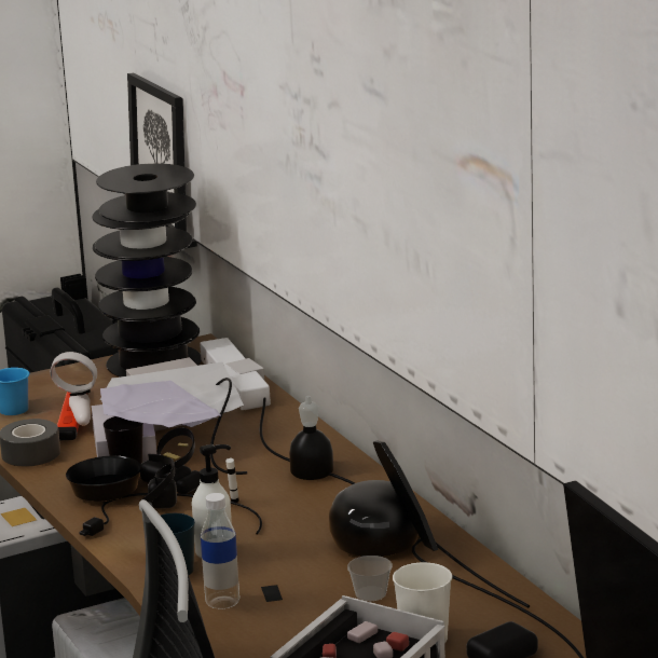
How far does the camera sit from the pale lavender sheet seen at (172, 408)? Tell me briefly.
It's roughly 3.95 metres from the lens.
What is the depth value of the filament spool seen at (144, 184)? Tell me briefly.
Close to 4.25 metres.
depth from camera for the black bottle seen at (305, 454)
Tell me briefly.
It's 3.81 metres away.
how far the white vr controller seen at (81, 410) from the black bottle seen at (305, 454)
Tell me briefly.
Looks like 0.51 metres.
